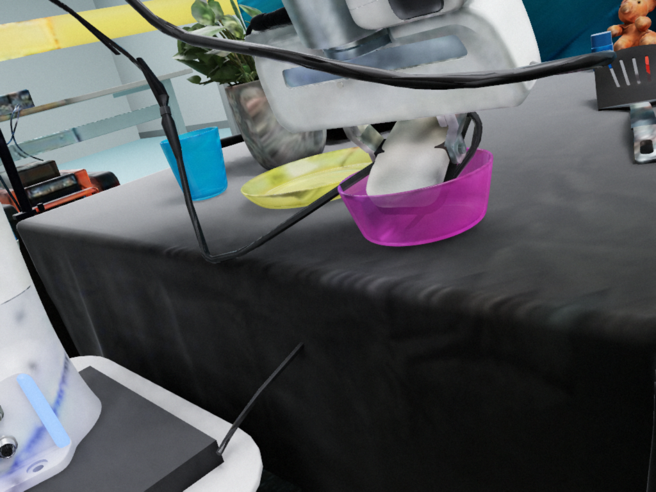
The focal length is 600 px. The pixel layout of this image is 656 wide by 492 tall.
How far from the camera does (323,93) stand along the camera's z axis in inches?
17.05

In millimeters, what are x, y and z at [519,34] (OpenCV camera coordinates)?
(111, -123, 350)

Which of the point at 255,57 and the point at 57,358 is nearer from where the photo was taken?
the point at 255,57

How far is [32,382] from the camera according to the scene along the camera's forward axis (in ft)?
1.626

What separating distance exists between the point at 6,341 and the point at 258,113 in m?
0.429

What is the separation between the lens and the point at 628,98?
0.693m

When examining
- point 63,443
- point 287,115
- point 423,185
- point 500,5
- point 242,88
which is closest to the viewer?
point 500,5

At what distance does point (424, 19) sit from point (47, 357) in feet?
1.369

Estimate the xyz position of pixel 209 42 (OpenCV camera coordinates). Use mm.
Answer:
(-48, -82, 244)

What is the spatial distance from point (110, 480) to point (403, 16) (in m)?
0.396

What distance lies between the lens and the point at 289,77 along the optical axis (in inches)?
17.34

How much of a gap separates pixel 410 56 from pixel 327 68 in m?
0.187

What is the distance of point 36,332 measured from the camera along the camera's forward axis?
0.522 metres

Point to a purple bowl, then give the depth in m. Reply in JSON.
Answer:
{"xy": [428, 225], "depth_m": 0.415}

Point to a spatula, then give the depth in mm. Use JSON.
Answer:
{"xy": [638, 100], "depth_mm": 686}

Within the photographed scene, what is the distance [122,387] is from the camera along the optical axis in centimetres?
60.9

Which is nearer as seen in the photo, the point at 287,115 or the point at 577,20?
the point at 287,115

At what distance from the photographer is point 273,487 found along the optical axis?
1079 millimetres

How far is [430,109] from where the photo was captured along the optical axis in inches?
15.67
